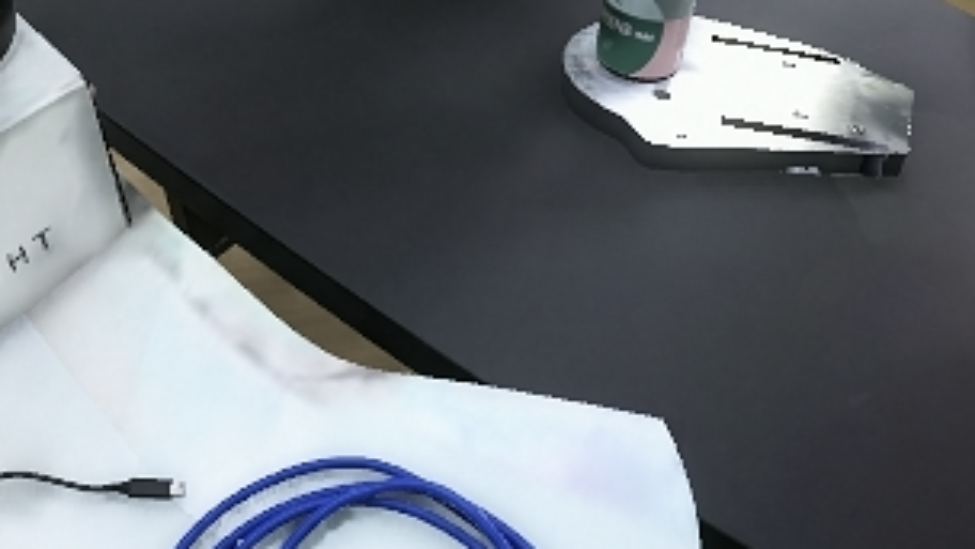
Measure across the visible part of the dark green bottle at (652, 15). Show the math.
Real size ≈ 6.1 cm
Edges: (601, 6), (689, 23)
Size in the image = √((689 - 601)² + (23 - 6)²) = 90 px
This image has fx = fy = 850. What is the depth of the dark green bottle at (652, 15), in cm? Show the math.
Depth = focal length · real size / size in the image = 850 · 6.1 / 90 = 57.6 cm
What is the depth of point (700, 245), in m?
0.51
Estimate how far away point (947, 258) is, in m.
0.54
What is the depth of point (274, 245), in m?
0.47
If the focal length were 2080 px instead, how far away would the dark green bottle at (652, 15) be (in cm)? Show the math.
Depth = focal length · real size / size in the image = 2080 · 6.1 / 90 = 141.0 cm
